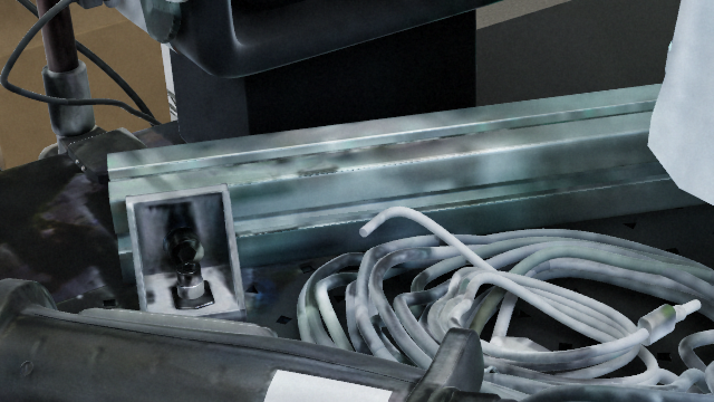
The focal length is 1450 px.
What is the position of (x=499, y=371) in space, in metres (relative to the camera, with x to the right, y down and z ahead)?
(0.048, 0.057, 0.487)

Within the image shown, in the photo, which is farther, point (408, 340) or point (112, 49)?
point (112, 49)

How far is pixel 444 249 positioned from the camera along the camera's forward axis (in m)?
0.547

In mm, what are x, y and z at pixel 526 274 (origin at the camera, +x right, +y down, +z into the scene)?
(65, 28, 554)

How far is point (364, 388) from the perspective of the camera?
0.431 metres

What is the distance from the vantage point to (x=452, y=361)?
0.433m

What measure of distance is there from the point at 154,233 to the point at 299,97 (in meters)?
0.097

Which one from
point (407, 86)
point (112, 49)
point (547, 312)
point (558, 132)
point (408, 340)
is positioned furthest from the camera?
point (112, 49)

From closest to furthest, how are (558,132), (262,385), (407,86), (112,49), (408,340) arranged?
(262,385) → (408,340) → (558,132) → (407,86) → (112,49)

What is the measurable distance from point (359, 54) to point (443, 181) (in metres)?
0.078

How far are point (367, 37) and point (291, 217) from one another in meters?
0.083

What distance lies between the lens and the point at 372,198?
578mm

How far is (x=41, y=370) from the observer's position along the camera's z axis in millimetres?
465

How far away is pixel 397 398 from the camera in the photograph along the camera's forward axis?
0.426 meters

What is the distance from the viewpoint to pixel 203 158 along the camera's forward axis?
0.583 meters

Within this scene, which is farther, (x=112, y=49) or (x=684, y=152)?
(x=112, y=49)

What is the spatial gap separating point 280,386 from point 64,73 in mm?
311

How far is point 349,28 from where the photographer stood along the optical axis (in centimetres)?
60.1

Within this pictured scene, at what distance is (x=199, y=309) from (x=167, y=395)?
0.104 metres

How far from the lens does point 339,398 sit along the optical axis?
16.91 inches

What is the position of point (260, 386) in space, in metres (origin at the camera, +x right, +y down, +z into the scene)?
(-0.029, 0.056, 0.438)

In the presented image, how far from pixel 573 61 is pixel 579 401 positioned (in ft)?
1.235

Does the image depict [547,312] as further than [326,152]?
No
